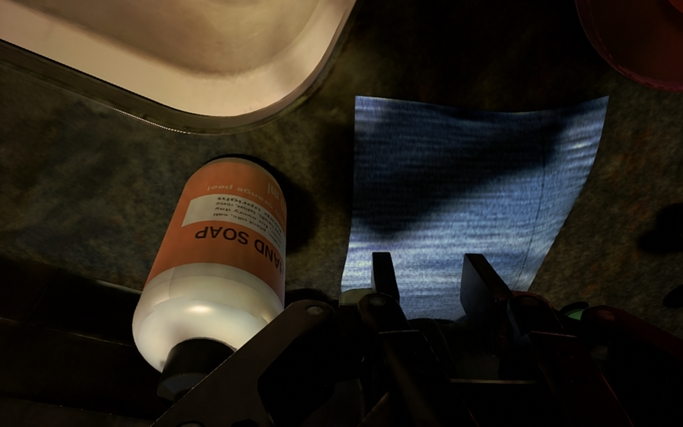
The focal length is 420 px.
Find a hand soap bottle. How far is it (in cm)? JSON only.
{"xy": [184, 299], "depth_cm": 16.6}
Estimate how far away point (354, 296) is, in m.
0.136
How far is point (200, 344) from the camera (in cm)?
16.7
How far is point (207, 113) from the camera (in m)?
0.270
